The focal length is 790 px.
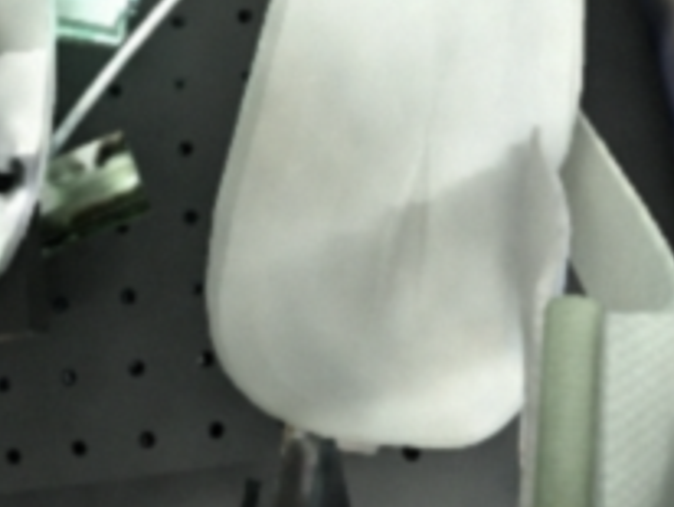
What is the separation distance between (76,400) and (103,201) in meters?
0.07

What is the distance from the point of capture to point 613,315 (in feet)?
0.34

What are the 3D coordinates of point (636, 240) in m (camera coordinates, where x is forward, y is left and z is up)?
(0.164, -0.065, 0.003)

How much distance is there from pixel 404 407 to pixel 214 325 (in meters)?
0.06

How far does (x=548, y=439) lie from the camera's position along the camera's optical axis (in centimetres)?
10.3

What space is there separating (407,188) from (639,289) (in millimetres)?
72

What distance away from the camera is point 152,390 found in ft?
0.89

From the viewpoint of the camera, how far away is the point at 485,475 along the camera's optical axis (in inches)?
11.60

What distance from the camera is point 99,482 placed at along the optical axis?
0.905ft

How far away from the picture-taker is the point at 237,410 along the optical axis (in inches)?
10.84

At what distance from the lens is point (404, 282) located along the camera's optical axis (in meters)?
0.21

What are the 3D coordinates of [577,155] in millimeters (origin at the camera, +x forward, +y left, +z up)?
(222, -70, 30)

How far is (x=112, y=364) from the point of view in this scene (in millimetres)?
272
